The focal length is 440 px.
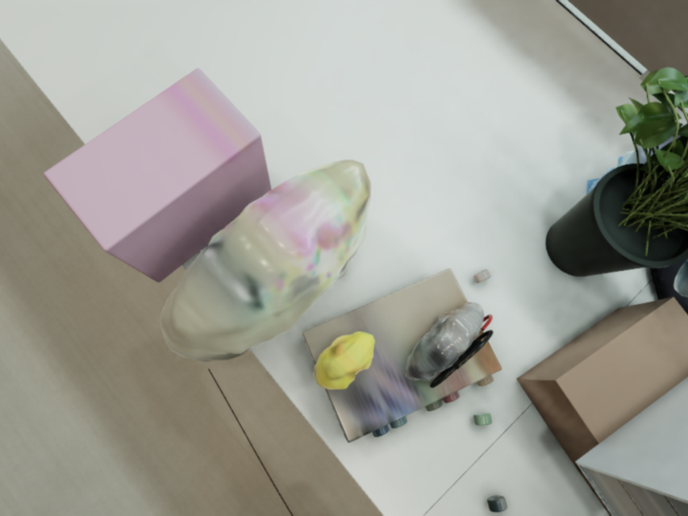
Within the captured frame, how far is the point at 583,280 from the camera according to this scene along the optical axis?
598 mm

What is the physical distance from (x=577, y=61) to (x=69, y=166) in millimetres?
714

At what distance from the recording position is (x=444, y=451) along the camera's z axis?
1.736ft

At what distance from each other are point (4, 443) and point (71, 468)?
0.196 metres

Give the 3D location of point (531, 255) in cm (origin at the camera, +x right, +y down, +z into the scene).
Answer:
(25.3, -0.3, 60.1)

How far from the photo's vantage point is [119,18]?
25.30 inches

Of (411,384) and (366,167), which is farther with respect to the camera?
(366,167)

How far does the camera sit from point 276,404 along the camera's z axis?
123.2 cm

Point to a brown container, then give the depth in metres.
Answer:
[564,393], 0.468 metres

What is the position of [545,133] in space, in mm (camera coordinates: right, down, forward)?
(293, -182, 651)

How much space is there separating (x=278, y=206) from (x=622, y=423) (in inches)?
16.41

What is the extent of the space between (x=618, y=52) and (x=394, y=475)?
0.705m

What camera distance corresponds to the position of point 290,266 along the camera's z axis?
0.419m

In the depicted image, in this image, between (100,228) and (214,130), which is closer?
(100,228)

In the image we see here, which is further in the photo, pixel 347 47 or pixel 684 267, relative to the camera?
pixel 347 47

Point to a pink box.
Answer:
(197, 136)

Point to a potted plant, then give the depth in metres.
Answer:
(598, 240), 0.488 metres

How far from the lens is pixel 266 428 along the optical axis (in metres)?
1.214

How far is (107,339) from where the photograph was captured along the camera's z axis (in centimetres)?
123.7

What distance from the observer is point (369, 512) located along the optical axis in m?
1.184
